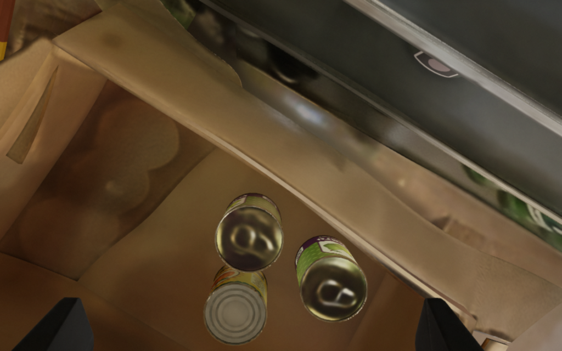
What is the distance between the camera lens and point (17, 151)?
425 mm

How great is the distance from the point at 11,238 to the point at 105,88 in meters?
0.17

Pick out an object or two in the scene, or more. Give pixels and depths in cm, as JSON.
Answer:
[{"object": "green can", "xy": [253, 215], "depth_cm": 49.0}]

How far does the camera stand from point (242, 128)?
420mm

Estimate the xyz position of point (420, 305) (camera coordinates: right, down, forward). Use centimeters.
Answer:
(11.2, 10.5, 47.6)

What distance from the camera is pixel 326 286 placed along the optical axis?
496 millimetres

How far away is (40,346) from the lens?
93mm

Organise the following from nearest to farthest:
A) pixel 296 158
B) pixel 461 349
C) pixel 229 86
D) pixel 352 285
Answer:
pixel 461 349
pixel 296 158
pixel 229 86
pixel 352 285

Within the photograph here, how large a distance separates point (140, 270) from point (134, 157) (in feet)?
0.38

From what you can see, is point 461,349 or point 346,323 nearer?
point 461,349

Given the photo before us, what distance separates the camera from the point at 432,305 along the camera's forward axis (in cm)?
10.4

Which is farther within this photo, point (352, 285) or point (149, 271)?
point (149, 271)

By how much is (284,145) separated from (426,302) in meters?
0.33

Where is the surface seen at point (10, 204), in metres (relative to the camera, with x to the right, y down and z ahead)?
(-0.233, 0.025, 0.510)

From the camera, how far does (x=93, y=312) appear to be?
55.4 cm

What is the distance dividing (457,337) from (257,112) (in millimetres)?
361

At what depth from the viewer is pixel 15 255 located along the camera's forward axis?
1.830 feet

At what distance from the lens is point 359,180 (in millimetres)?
452
